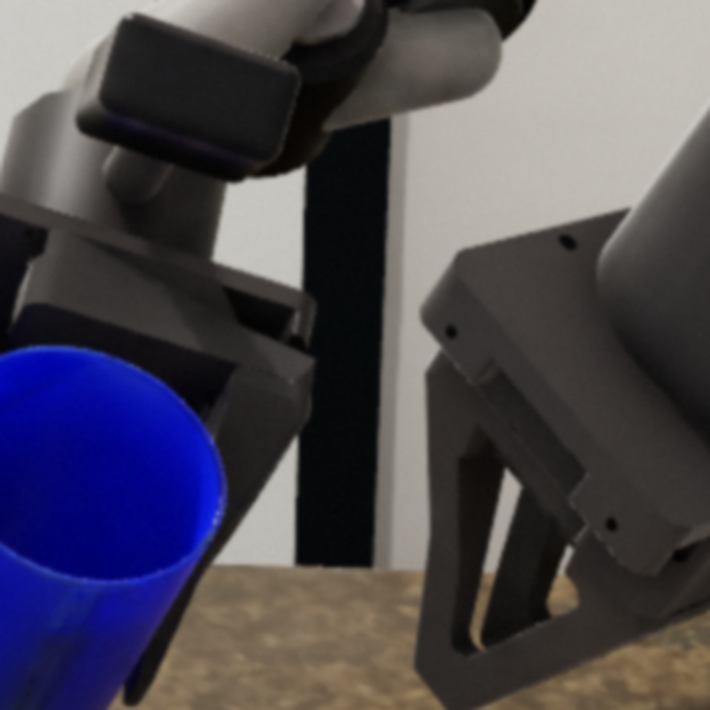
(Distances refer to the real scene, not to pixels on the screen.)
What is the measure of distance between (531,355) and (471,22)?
32.9cm

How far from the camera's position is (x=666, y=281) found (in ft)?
1.775

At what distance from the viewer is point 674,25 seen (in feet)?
7.936

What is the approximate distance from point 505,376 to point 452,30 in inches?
11.76

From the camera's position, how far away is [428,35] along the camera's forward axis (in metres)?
0.845

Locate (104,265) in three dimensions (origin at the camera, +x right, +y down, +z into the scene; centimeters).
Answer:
(-5.9, -2.1, 74.9)

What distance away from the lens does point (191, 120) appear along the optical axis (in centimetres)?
69.1

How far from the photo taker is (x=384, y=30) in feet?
2.719

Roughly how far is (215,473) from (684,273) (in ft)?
0.625

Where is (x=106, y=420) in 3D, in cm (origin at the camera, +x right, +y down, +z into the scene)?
(-5.7, 1.5, 72.3)

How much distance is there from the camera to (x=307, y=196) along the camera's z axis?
2.456m

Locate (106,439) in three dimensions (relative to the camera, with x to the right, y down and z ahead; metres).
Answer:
(-0.057, 0.019, 0.727)

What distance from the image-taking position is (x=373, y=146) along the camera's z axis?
8.006 ft

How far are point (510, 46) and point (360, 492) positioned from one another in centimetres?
39.2

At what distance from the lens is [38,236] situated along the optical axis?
75.4 cm

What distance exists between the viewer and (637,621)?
0.554 meters

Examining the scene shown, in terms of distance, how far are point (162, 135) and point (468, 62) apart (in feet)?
0.561
